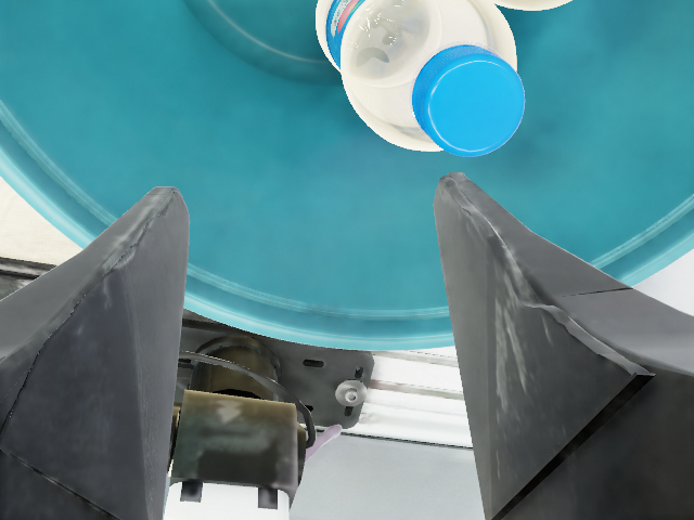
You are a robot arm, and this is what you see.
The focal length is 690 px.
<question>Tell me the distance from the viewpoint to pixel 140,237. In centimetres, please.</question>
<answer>11.7 centimetres</answer>
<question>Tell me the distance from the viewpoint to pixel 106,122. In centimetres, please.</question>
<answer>21.5 centimetres</answer>
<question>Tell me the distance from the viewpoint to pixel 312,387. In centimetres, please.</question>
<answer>51.5 centimetres</answer>
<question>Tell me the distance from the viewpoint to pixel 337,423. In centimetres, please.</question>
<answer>53.1 centimetres</answer>
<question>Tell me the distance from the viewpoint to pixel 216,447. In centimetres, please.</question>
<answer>36.7 centimetres</answer>
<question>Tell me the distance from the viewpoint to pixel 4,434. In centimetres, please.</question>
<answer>7.1 centimetres</answer>
